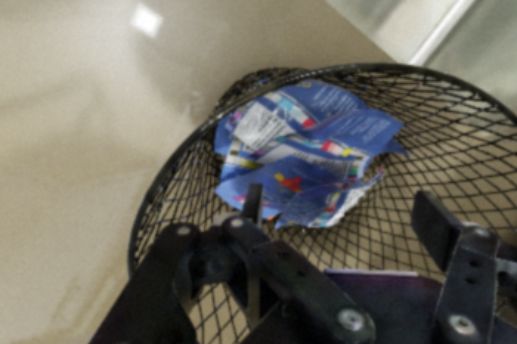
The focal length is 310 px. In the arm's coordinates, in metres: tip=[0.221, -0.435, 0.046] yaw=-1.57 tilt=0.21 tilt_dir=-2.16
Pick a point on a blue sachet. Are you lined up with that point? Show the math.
Blue sachet: pixel (315, 208)
Going straight down, the gripper lands at: (323, 174)
Offset right in the picture ≈ -0.001 m
Offset up in the picture ≈ -0.029 m
Picture right, in the arm's axes = (cos(yaw), sin(yaw)) = (cos(-1.57), sin(-1.57)) = (0.001, -1.000)
Picture up, in the arm's axes = (-sin(yaw), cos(yaw)) = (1.000, 0.001)
Move = offset right · picture right + offset up · picture up = -0.001 · (0.001, -1.000) + (-0.029) · (1.000, 0.001) = (-0.029, 0.001) m
Goal = tip + move = (0.221, -0.435) + (-0.029, 0.001) = (0.192, -0.434) m
Length of the move = √((-0.029)² + 0.001²) = 0.029 m
Lined up (within 0.02 m)? 0.029 ≥ 0.02, so no
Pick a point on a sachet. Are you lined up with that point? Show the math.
Sachet: pixel (358, 142)
Going straight down, the gripper lands at: (323, 174)
Offset right in the picture ≈ 0.016 m
Offset up in the picture ≈ 0.024 m
Picture right, in the arm's axes = (cos(yaw), sin(yaw)) = (cos(-1.57), sin(-1.57)) = (0.001, -1.000)
Picture up, in the arm's axes = (-sin(yaw), cos(yaw)) = (1.000, 0.001)
Move = offset right · picture right + offset up · picture up = 0.016 · (0.001, -1.000) + 0.024 · (1.000, 0.001) = (0.024, -0.016) m
Goal = tip + move = (0.221, -0.435) + (0.024, -0.016) = (0.245, -0.451) m
Length of the move = √(0.024² + (-0.016)²) = 0.029 m
Lined up (within 0.02 m)? 0.029 ≥ 0.02, so no
